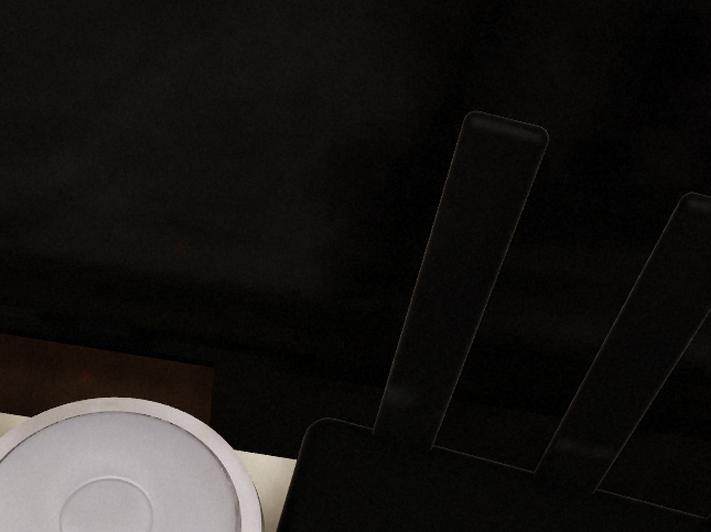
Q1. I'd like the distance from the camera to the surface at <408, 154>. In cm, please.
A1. Roughly 29.5 cm

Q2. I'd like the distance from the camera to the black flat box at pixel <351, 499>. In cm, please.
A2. Roughly 30.5 cm

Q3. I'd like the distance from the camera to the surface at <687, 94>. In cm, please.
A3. Roughly 27.1 cm

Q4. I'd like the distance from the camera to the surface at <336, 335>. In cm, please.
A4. Roughly 35.9 cm

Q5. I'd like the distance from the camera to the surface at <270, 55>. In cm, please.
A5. Roughly 27.3 cm

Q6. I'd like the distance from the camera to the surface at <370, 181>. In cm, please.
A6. Roughly 30.4 cm

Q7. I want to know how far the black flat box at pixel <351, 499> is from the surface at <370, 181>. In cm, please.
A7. Roughly 9.5 cm

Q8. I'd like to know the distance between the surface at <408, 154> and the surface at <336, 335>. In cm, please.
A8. Roughly 8.8 cm

